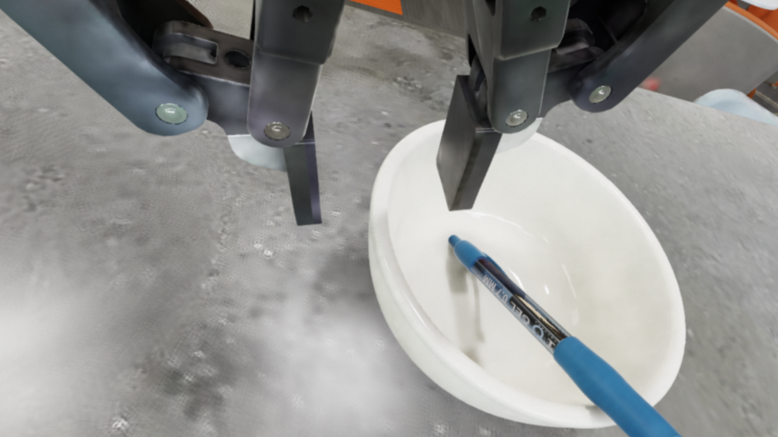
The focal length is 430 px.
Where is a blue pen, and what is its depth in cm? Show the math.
Pixel: (597, 375)
Edges: (572, 380), (598, 354)
Size in the image = sqrt((598 - 572)**2 + (380 - 354)**2) = 37 px
Physical size ~ 1.2 cm
Distance = focal length * physical size / size in the image = 430 * 1.2 / 37 = 13.9 cm
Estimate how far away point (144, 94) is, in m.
0.077
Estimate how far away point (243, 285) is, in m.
0.181
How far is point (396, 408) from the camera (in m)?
0.173
